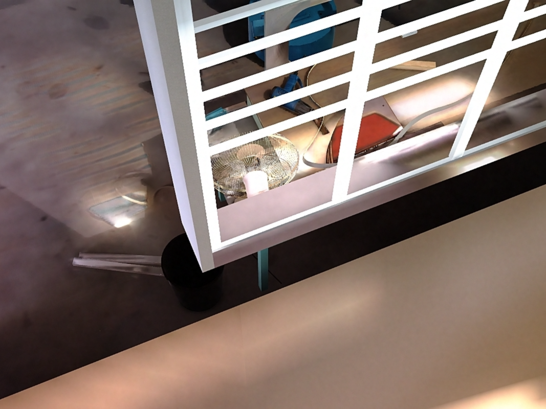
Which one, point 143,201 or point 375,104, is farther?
point 143,201

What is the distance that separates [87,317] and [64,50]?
1.886 meters

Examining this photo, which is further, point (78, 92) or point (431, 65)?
point (78, 92)

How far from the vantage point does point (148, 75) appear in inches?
189.26

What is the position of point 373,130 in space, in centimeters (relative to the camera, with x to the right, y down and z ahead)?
(47.0, -34.5, 349.8)

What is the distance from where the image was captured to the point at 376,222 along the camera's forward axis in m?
4.308

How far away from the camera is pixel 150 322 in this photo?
400.9 cm

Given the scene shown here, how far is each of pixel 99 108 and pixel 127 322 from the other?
4.734 feet

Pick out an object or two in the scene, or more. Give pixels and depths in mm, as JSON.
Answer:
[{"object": "electric fan", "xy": [248, 158], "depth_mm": 3285}, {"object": "edge banding strip", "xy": [406, 127], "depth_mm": 3507}]

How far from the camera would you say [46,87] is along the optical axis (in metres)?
4.758

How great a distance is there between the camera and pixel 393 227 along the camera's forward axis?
14.090ft

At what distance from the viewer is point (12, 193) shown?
438.5 centimetres

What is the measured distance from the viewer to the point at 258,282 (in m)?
4.125

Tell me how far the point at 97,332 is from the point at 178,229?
0.728 m

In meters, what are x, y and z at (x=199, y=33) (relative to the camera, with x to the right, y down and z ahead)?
(-0.487, -1.140, 4.980)

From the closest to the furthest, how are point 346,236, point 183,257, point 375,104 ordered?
point 375,104 < point 183,257 < point 346,236

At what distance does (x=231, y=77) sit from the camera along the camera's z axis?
4.805 m

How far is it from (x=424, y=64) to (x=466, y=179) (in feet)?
3.096
